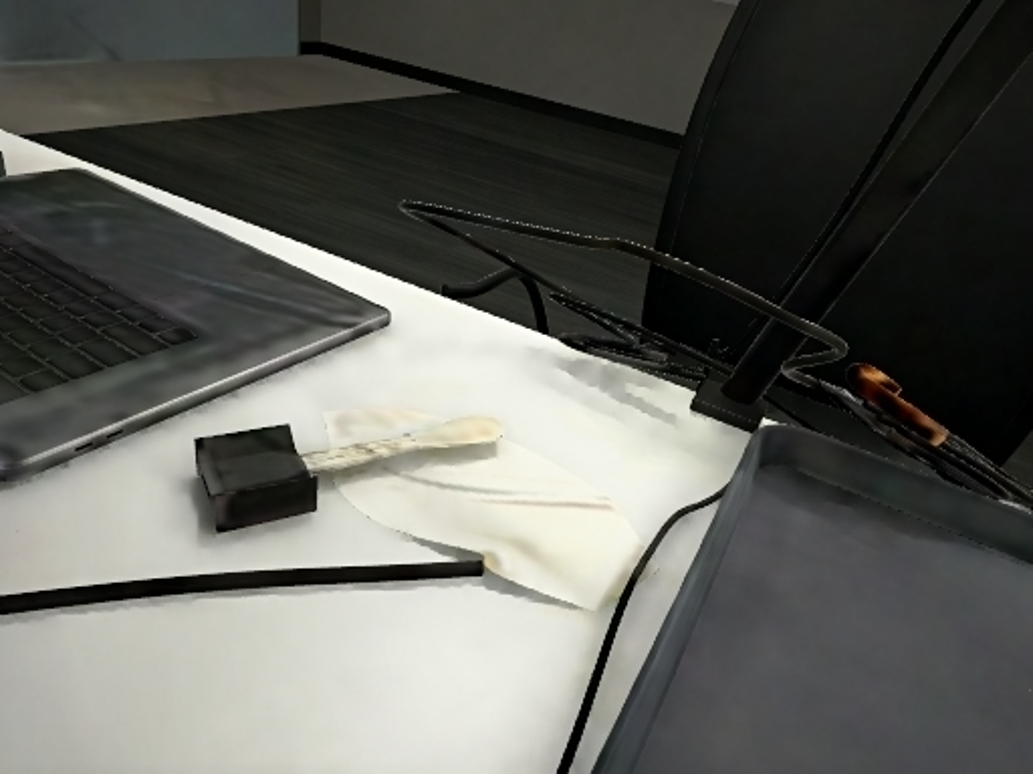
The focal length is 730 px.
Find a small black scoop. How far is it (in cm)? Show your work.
Pixel: (263, 476)
Edges: (205, 486), (502, 426)
Size in pixels = √((502 - 205)² + (486 - 426)²) = 303 px
Actual size ≈ 15.1 cm
Depth = focal length × actual size / size in pixels = 730 × 15.1 / 303 = 36.4 cm
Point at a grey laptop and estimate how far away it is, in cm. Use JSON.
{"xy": [176, 339], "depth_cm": 42.5}
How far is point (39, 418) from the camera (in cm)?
34.6
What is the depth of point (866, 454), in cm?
41.0
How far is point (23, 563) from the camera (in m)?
0.285
